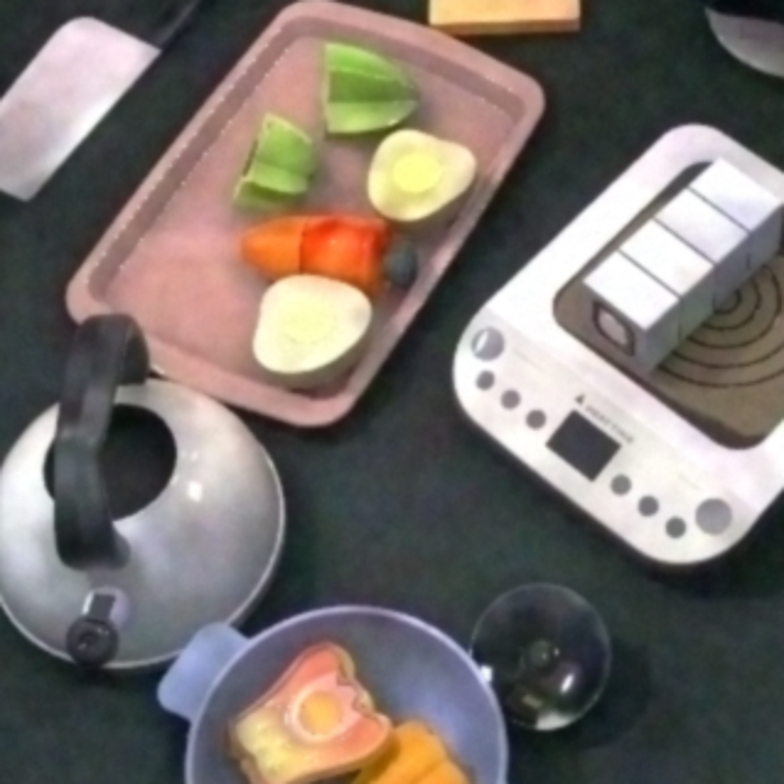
Edge to edge, how wide is the halved toy food at (423,185)? (Unit: cm) Tell me briefly.
4.8 cm wide.
Which of the halved toy food at (423,185) and the toy kettle at (195,537) is at the front, depth-wise? Answer in a sentence.
The toy kettle is the nearer one.
